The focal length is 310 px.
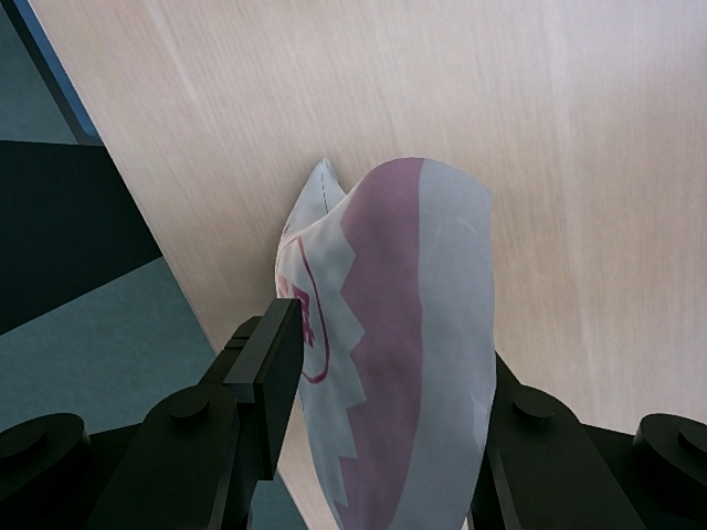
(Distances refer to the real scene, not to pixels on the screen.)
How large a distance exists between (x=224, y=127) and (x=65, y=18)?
0.287ft

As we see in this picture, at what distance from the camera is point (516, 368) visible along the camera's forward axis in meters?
0.217

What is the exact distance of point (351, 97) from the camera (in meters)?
0.164

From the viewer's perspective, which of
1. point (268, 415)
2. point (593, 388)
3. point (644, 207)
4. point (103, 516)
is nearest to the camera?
point (103, 516)

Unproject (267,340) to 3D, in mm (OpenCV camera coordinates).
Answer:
(-17, 15, 64)

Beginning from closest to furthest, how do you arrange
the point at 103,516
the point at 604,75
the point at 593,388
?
the point at 103,516, the point at 604,75, the point at 593,388

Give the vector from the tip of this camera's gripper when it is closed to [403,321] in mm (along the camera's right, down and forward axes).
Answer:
(7, -11, -33)

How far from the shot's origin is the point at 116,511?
0.032 metres

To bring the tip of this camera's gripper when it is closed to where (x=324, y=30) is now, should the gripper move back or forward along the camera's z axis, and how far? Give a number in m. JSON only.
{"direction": "forward", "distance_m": 0.071}

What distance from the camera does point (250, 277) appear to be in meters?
0.196

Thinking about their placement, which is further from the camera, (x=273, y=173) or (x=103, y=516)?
(x=273, y=173)

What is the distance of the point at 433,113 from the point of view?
16.6 cm

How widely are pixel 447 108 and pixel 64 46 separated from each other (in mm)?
198

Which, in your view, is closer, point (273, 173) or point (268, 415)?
point (268, 415)

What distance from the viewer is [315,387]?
0.100 metres

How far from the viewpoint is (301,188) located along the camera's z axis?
17.9 centimetres

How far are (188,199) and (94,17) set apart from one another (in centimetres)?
9.4

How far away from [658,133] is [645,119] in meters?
0.011

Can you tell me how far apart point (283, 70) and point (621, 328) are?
261 mm

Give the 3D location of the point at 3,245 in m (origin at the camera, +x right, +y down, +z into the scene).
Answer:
(-0.268, -0.015, 0.239)

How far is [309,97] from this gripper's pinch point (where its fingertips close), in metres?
0.137

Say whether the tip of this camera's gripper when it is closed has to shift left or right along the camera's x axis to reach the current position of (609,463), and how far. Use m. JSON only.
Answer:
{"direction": "right", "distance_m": 0.033}

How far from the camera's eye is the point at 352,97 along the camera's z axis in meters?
0.164

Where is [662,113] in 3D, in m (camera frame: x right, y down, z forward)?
(0.164, -0.081, 0.166)

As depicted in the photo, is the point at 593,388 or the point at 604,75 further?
the point at 593,388

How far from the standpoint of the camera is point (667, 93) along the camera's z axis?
0.163m
